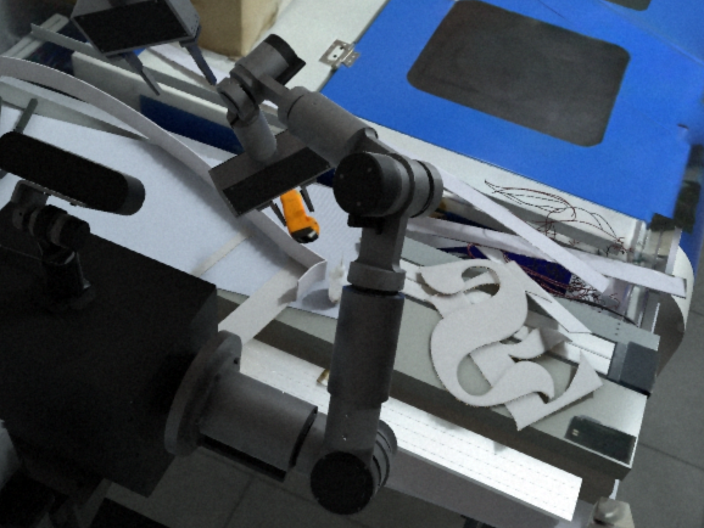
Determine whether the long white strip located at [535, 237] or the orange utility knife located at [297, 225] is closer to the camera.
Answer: The orange utility knife.
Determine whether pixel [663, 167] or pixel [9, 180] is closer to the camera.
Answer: Pixel [9, 180].
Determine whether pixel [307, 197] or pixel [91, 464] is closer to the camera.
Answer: Pixel [91, 464].
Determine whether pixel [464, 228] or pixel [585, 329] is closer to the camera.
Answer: Pixel [585, 329].
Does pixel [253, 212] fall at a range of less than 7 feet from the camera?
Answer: Yes.
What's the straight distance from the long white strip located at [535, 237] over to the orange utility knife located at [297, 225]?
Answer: 1.8 feet.
